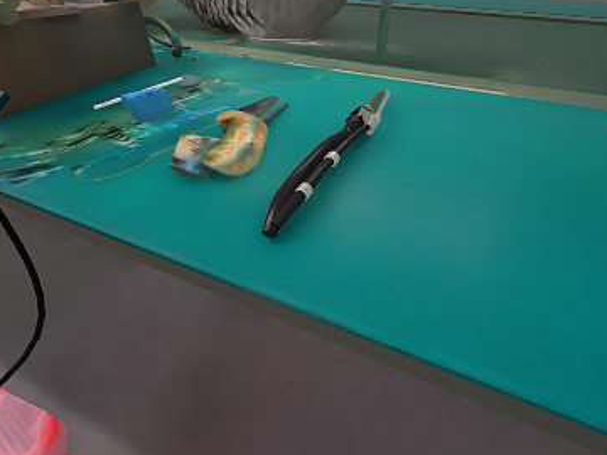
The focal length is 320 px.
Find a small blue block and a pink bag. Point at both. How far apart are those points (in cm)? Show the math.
Small blue block: at (135, 105), depth: about 26.0 cm
Pink bag: at (17, 432), depth: about 25.2 cm
Difference across the image: about 27.3 cm
Depth difference = 26.0 - 25.2 = 0.8 cm
Distance = sqrt(difference across the image^2 + depth difference^2) = sqrt(27.3^2 + 0.8^2) = 27.3 cm
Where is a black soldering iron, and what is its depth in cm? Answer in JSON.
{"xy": [275, 216], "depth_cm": 16.2}
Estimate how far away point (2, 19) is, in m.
0.236
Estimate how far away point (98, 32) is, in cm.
31.8
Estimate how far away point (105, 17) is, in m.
0.320
